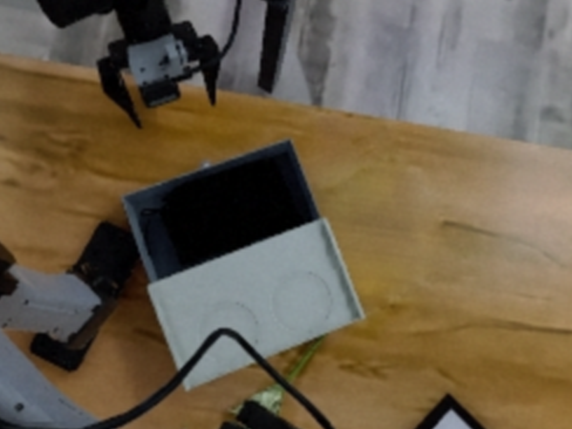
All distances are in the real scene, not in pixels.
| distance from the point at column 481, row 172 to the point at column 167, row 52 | 50.0 cm |
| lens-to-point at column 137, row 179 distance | 87.9 cm |
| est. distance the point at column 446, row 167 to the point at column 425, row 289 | 18.2 cm |
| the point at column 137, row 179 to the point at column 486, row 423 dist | 60.6 cm |
